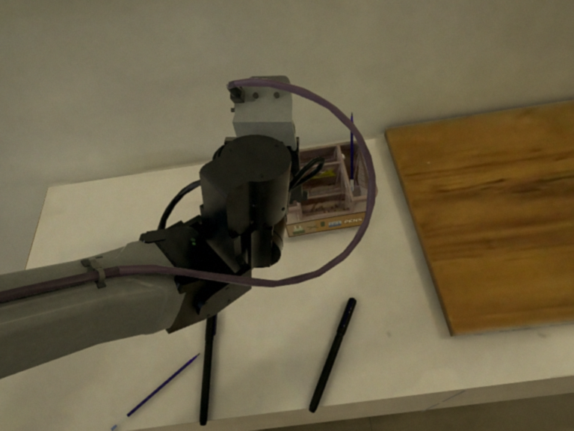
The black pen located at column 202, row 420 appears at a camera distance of 456 millimeters.
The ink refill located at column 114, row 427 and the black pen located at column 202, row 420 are 110 millimeters apart.
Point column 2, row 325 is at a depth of 212 millimeters.
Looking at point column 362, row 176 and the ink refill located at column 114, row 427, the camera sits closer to the ink refill located at column 114, row 427.
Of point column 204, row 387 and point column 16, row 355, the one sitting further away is point column 204, row 387.
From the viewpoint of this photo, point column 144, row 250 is 306 millimeters away.
